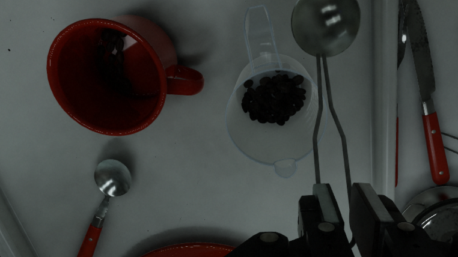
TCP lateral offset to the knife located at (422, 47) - 11.7 centimeters right
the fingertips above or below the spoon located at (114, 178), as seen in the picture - below
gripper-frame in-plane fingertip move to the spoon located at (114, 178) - 19.9 centimeters left; 8.8 centimeters down
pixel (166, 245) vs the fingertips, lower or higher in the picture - lower
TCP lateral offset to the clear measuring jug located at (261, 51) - 3.5 centimeters left
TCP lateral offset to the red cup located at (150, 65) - 14.2 centimeters left
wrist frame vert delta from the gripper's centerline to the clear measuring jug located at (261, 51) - 5.3 centimeters up
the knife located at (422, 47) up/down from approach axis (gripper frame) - 5.2 centimeters up
